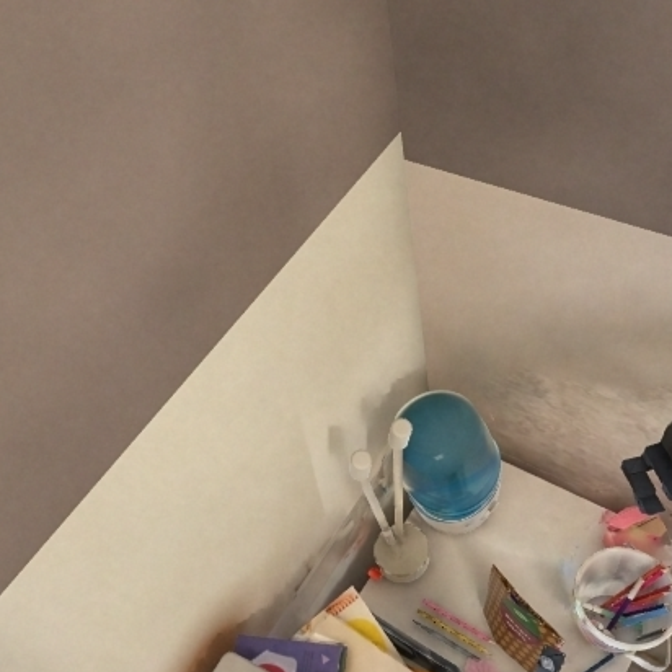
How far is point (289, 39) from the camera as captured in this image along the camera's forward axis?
29.36 inches

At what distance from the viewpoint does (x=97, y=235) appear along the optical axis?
626mm

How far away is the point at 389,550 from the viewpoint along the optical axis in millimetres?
1327

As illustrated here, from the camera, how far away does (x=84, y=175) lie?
592 mm

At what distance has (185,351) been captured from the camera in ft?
2.582

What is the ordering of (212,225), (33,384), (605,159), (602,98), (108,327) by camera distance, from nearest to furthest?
(33,384)
(108,327)
(212,225)
(602,98)
(605,159)

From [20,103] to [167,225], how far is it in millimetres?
194

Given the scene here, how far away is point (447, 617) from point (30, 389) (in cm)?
92.0

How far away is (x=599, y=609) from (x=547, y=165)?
73.3 centimetres

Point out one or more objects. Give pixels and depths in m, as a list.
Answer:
- nut bag (526,632): 1.125 m
- white stand (402,539): 1.337 m

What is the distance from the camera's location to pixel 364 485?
1.128 m

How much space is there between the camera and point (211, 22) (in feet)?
2.126

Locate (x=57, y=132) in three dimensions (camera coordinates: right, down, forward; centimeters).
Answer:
(-21.5, -15.7, 55.7)

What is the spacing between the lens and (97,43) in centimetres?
55.8

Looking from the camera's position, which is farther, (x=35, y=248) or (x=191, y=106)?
(x=191, y=106)

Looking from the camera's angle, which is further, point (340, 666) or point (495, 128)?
point (340, 666)

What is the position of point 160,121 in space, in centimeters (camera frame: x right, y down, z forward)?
(-15.6, -19.0, 64.0)

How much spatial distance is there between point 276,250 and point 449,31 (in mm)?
327
